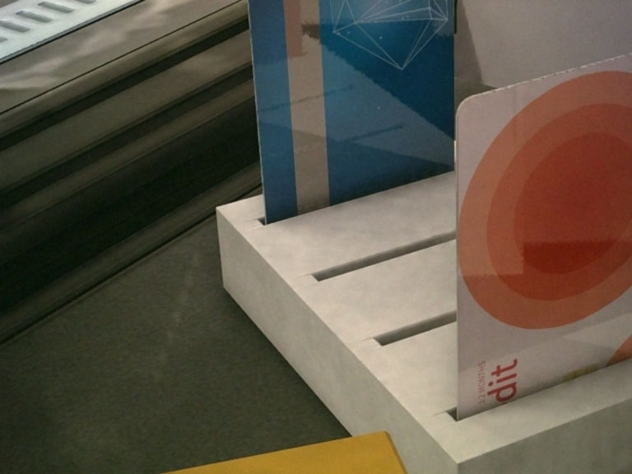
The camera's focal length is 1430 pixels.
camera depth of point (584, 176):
10.6in
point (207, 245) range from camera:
15.4in
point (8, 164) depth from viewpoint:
17.2in
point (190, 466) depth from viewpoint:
12.2in
